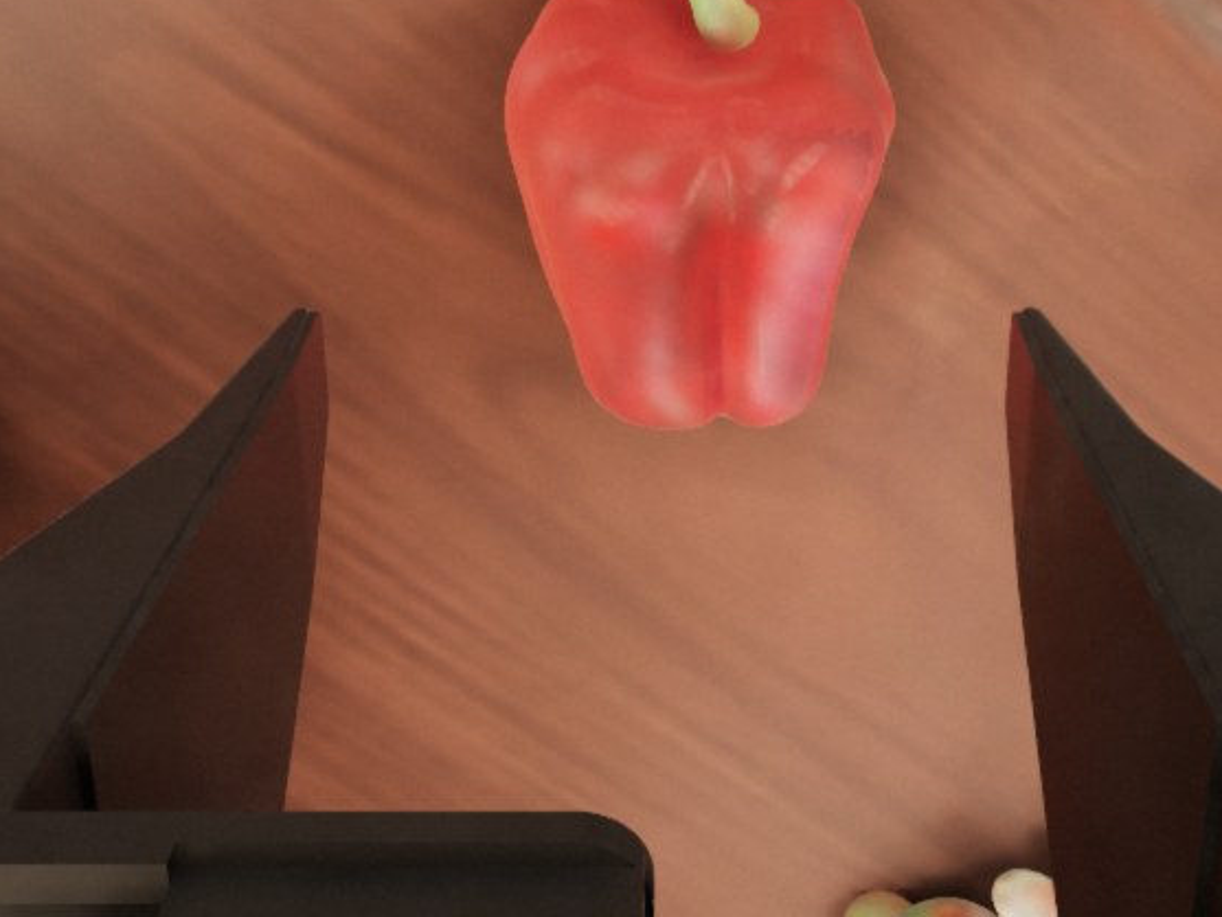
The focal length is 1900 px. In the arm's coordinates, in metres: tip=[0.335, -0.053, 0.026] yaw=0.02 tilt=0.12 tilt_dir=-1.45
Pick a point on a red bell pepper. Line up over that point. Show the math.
Red bell pepper: pixel (738, 207)
Going straight down, the gripper lands at: (667, 177)
Gap right in the picture ≈ 0.009 m
Gap up in the picture ≈ -0.005 m
Picture right, in the arm's axes = (cos(yaw), sin(yaw)) = (cos(0.02), sin(0.02)) = (1.000, 0.020)
Picture up, in the arm's axes = (-sin(yaw), cos(yaw)) = (-0.020, 1.000)
Move = gap right * picture right + gap up * picture up = 0.009 * (1.000, 0.020) + (-0.005) * (-0.020, 1.000) = (0.009, -0.005) m
New position = tip + move = (0.335, -0.053) + (0.009, -0.005) = (0.344, -0.058) m
Distance to move = sqrt(0.009^2 + (-0.005)^2) = 0.010 m
Lined up before the move (within 0.02 m)? 0.010 < 0.02, so yes
